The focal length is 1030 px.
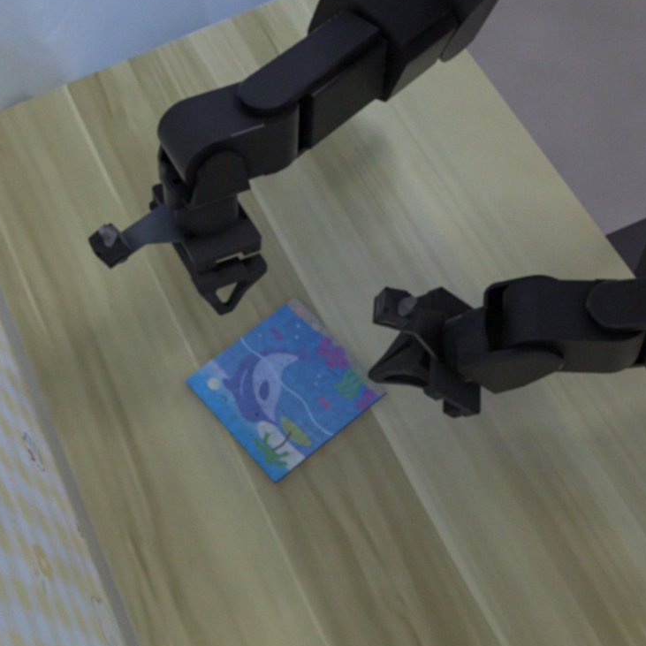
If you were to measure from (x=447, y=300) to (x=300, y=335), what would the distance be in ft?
0.689

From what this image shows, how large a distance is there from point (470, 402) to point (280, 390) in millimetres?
225

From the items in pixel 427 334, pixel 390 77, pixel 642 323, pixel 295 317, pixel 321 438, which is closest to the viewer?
pixel 642 323

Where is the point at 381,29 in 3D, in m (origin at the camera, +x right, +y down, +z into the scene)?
(0.051, -0.257, 0.899)

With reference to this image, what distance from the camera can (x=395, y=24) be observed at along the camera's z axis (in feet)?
2.949

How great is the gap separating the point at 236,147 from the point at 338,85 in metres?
0.110

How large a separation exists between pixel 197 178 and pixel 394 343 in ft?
0.762

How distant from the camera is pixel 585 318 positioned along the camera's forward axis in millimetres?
812

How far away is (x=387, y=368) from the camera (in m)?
0.919

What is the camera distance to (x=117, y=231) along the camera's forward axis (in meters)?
0.883

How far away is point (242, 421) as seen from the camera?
1.020m

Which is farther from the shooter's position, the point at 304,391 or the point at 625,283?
the point at 304,391

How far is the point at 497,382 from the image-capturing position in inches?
33.87

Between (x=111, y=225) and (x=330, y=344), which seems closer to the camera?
(x=111, y=225)

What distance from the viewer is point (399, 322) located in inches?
32.91

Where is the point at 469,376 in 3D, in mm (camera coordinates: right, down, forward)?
(122, 44, 855)

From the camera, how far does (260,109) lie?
0.826m

